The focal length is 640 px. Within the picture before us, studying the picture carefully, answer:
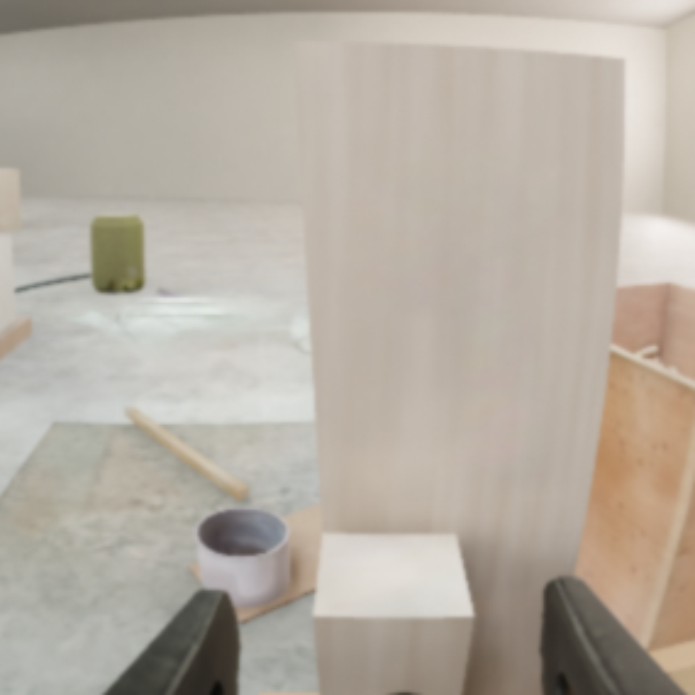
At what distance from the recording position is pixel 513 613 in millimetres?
105

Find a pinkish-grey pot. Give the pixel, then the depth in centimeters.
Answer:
[228,537], 57.1 centimeters

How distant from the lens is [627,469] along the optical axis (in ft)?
1.441

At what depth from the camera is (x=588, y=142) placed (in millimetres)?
81

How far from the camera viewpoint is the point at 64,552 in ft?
1.855

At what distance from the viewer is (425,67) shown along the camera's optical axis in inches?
3.08

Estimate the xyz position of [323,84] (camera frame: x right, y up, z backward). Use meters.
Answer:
(-0.003, 0.035, -0.080)

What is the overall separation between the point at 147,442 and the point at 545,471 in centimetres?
78.2

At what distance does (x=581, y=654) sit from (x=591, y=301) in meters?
0.050

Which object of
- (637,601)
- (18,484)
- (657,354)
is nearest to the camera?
(637,601)

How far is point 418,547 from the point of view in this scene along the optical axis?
0.096 meters

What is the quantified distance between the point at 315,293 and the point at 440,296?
0.017 m

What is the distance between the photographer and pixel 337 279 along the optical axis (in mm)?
87

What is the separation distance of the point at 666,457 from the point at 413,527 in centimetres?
36.5

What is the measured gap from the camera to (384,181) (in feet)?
0.273

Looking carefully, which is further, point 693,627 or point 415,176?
point 693,627

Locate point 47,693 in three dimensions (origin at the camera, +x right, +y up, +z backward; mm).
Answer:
(-218, -265, -392)

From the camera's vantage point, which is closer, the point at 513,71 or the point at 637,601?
the point at 513,71
